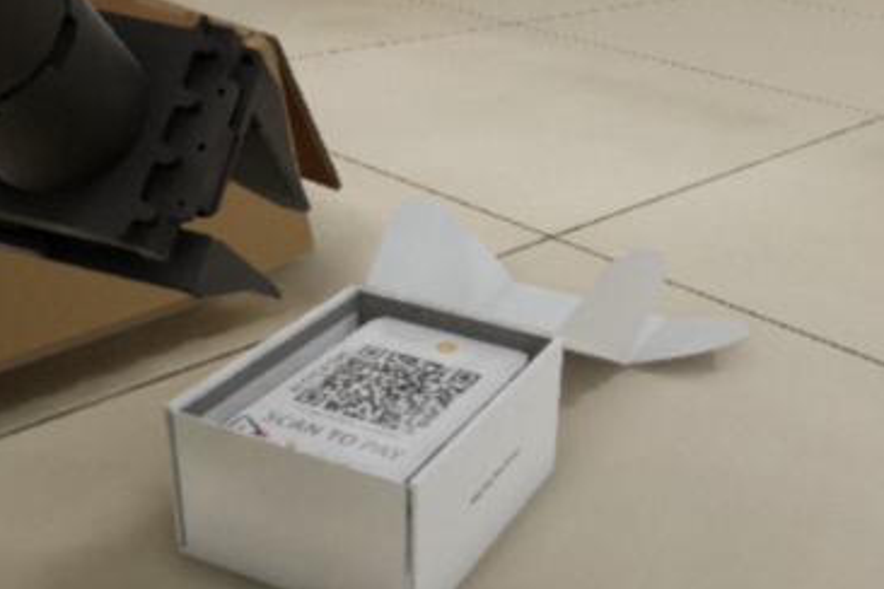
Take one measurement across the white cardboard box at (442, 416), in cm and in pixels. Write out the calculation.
Real size ≈ 15.2 cm
Edges: (332, 297), (524, 506)
Apparent size = √((524 − 332)² + (506 − 297)²) = 284 px
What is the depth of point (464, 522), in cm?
51.3
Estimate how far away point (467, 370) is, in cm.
56.6
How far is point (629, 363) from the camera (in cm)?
72.5
